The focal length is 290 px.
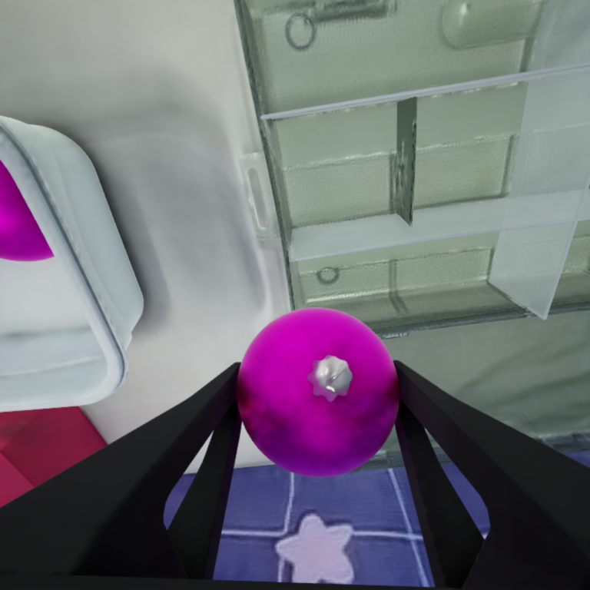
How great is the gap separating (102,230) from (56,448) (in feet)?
0.651

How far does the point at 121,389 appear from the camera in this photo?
26.5cm

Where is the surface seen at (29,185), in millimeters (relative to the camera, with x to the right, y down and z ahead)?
(-108, -45, 120)

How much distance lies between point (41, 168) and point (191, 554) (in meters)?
0.163

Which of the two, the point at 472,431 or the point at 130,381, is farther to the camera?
the point at 130,381

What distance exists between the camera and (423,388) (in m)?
0.085

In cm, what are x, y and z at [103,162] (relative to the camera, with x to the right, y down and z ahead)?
(-11.7, -8.1, 18.0)

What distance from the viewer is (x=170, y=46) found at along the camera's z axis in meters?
0.156

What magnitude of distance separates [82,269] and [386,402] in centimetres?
14.7

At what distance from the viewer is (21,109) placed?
16.7 centimetres

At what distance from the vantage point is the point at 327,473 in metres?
0.089

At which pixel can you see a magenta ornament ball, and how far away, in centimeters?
(288,409), 8.3 centimeters

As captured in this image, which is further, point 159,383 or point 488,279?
point 159,383

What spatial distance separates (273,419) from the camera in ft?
0.279

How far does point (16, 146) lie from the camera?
0.117 m

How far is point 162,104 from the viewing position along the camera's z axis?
167mm

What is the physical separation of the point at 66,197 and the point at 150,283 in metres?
0.081

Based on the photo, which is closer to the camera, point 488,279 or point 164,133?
point 164,133
